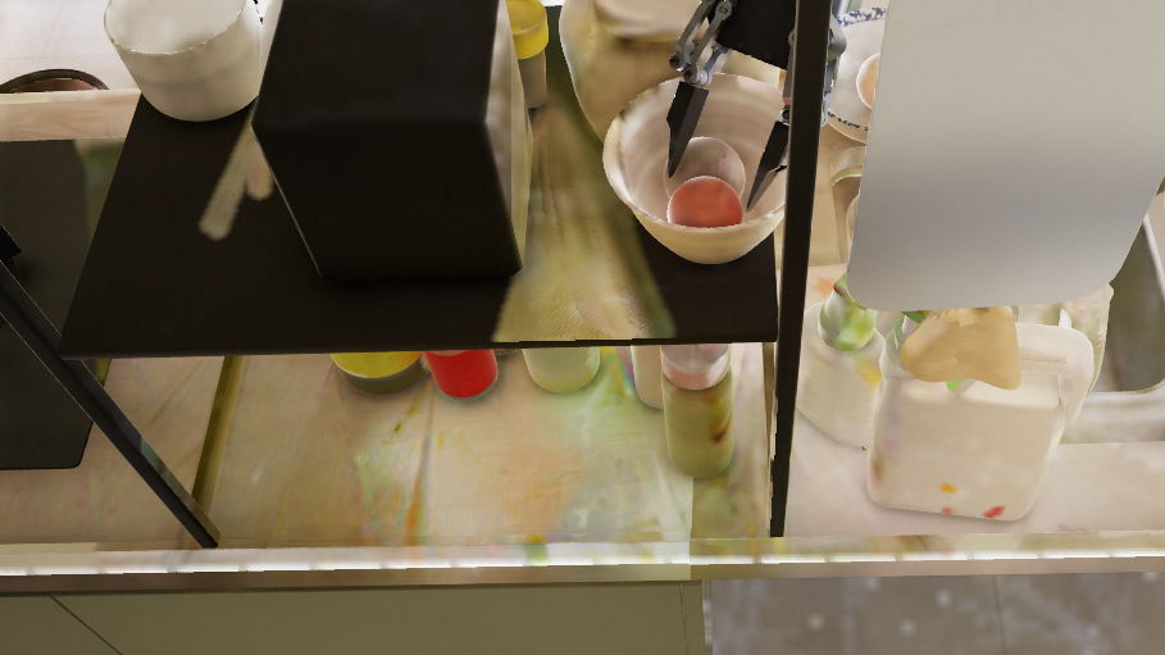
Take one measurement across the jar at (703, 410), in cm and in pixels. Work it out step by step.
Physical size: about 5.7 cm
Edge pixels: (664, 412), (733, 409)
Size in pixels = sqrt((733 - 664)^2 + (412 - 409)^2) = 69 px
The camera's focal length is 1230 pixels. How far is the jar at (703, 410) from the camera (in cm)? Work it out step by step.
Distance from the camera = focal length * physical size / size in pixels = 1230 * 5.7 / 69 = 101.6 cm
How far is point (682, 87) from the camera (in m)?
0.780
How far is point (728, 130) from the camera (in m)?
0.842
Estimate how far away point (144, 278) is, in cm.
85.1
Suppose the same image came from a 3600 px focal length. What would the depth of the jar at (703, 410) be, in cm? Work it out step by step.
Distance from the camera = focal length * physical size / size in pixels = 3600 * 5.7 / 69 = 297.4 cm
